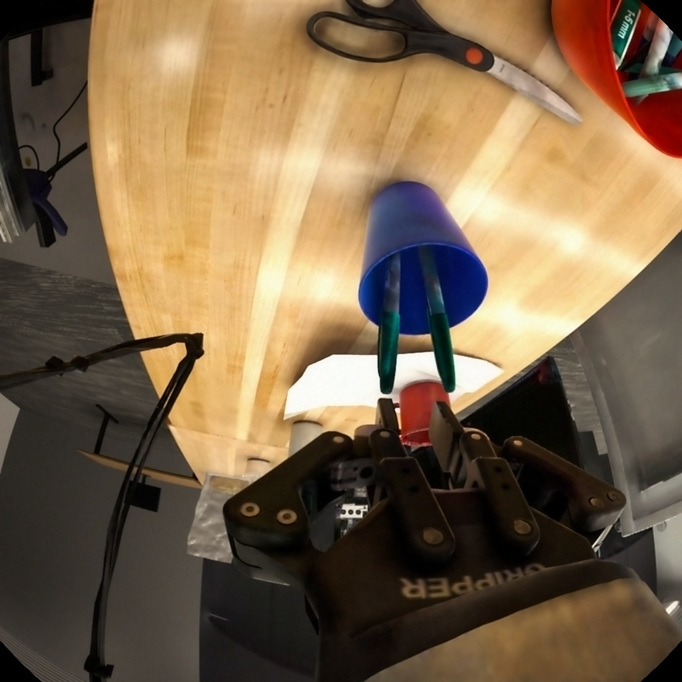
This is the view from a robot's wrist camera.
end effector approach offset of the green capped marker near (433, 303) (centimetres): 6
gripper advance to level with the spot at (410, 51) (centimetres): 1
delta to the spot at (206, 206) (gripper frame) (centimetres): 16 left, 13 up, 10 forward
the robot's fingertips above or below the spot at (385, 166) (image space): below
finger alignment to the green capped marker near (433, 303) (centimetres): 2 right, 5 up
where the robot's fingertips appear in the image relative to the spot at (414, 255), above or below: below
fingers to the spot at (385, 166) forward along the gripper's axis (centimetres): 8
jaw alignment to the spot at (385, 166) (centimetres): 1 left, 15 up
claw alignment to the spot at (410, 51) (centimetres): 0 right, 21 up
